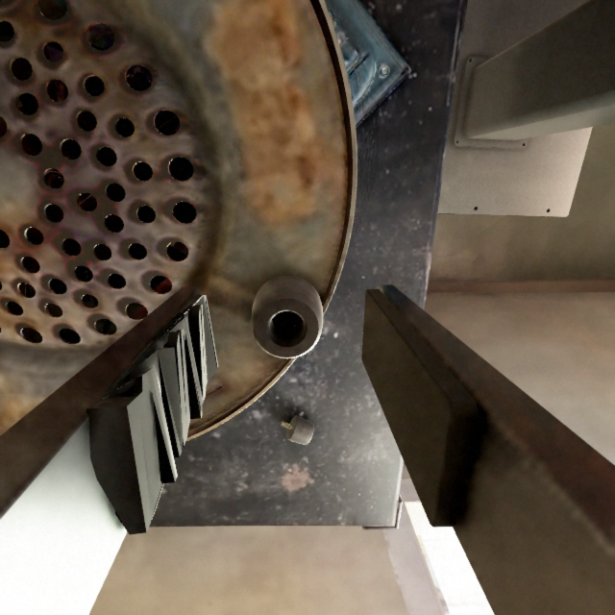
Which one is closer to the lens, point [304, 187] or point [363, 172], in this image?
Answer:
point [304, 187]
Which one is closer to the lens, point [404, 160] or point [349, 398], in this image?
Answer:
point [404, 160]
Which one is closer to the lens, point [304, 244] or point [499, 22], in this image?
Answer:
point [304, 244]
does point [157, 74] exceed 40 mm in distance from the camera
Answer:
Yes
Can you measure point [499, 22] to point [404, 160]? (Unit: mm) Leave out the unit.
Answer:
854
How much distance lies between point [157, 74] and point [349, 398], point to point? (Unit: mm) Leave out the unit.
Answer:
264
